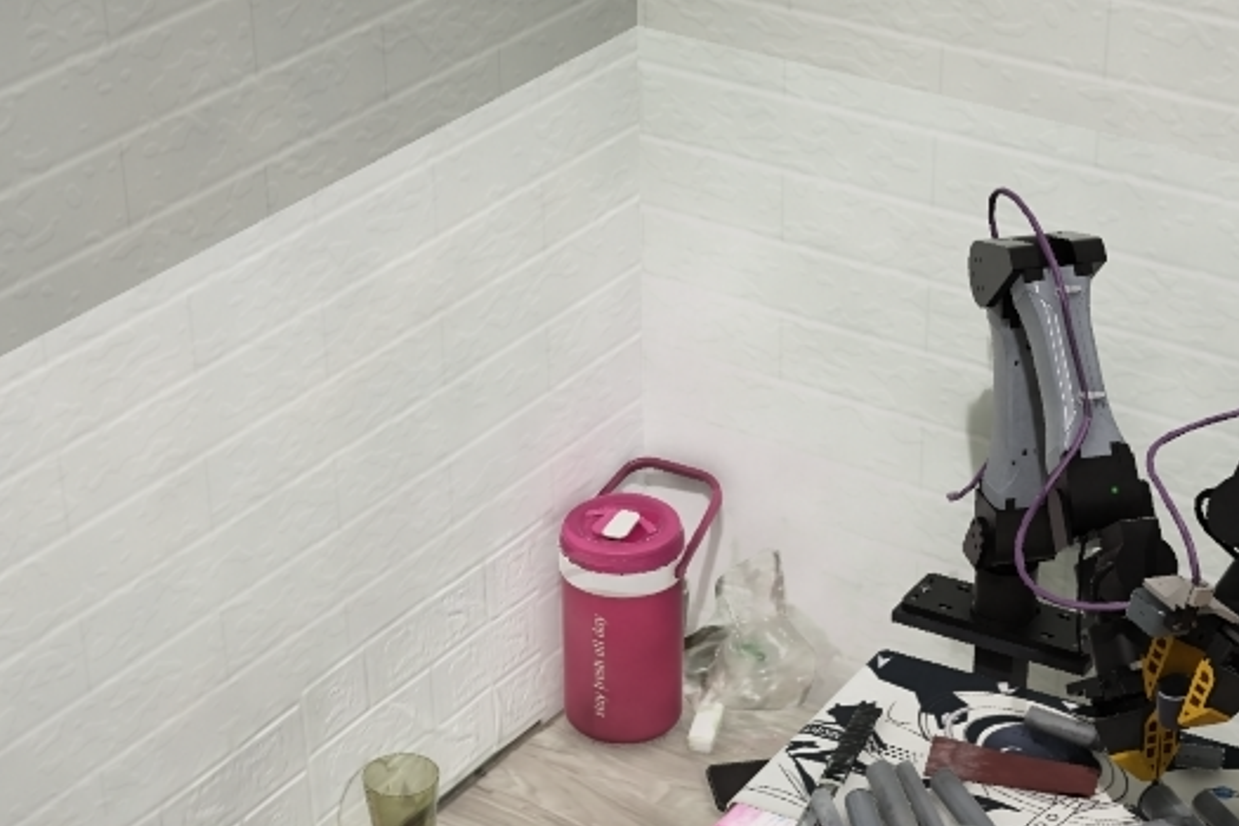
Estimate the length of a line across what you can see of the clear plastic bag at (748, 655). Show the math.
Physical size: about 16.9 cm
Edge pixels: (746, 559), (750, 710)
Apparent size = sqrt((750 - 746)^2 + (710 - 559)^2) = 151 px
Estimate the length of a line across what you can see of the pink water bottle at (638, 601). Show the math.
Physical size: about 13.5 cm
Edge pixels: (562, 587), (683, 610)
Apparent size = sqrt((683 - 562)^2 + (610 - 587)^2) = 123 px
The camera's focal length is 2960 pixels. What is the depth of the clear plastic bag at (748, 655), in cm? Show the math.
Distance from the camera = focal length * physical size / apparent size = 2960 * 16.9 / 151 = 331.3 cm
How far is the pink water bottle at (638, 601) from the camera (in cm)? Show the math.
Distance from the camera = focal length * physical size / apparent size = 2960 * 13.5 / 123 = 324.9 cm
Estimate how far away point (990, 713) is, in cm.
279.3
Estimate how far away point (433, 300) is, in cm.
288.8
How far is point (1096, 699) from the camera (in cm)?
262.0
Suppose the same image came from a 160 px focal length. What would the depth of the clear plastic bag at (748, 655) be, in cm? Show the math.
Distance from the camera = focal length * physical size / apparent size = 160 * 16.9 / 151 = 17.9 cm
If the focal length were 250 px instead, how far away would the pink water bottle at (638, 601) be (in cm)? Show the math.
Distance from the camera = focal length * physical size / apparent size = 250 * 13.5 / 123 = 27.4 cm
